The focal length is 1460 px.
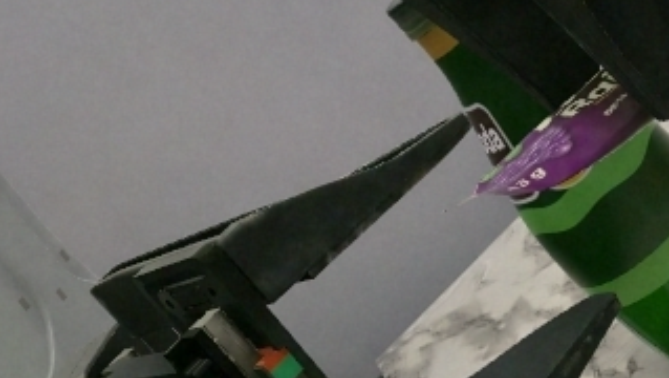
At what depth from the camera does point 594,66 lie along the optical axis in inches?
17.82

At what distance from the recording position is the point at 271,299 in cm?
35.5

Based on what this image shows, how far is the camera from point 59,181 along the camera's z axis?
2.978ft

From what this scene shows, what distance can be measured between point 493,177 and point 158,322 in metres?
0.11

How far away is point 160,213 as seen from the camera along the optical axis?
3.010 feet

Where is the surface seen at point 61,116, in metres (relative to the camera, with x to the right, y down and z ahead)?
(-0.165, -0.044, 0.902)

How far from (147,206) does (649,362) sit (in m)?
0.40

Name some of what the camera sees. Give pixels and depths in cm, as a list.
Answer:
- candy bag [577,129]: 40.2 cm

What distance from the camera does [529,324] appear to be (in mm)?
746

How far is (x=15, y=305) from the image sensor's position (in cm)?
56.1

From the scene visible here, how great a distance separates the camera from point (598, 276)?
0.56 metres

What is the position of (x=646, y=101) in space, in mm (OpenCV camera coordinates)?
(85, -24, 393)

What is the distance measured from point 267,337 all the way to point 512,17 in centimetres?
14.7

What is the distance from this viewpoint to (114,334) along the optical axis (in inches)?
18.82
